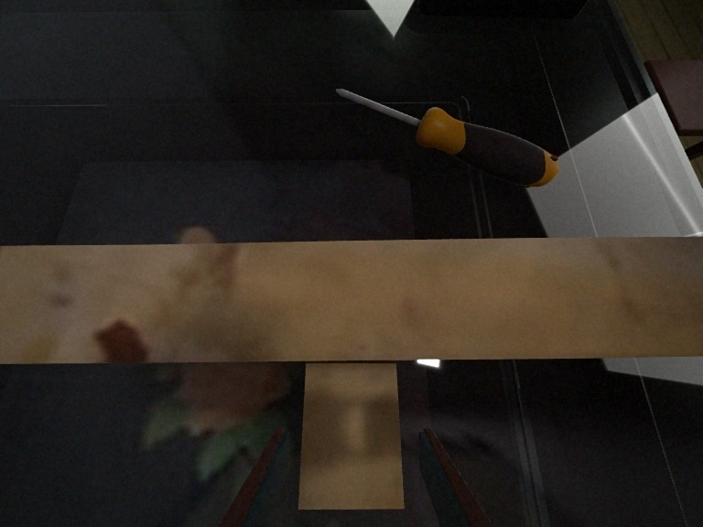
### Between the long light wooden plank at 60,326 and the surface at 449,520, which is nearer the lens?
The surface at 449,520.

### How far does the surface at 526,259 lie from the point of view of this shot?
14.4 cm.

### What's the depth of the small light wooden block at 356,425 in this frame?
12.9 cm.

